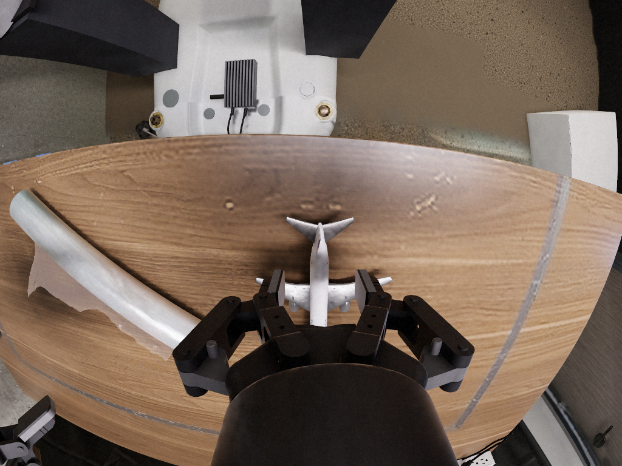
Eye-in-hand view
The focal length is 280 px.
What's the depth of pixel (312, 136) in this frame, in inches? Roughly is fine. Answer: Around 9 inches.
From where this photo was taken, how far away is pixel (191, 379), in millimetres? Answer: Around 102 millimetres.
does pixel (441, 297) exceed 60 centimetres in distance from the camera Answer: No.
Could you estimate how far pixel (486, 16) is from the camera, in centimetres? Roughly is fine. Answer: Around 79 centimetres.
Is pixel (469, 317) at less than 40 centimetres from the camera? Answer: Yes.
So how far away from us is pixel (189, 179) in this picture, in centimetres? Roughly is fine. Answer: Around 23 centimetres.
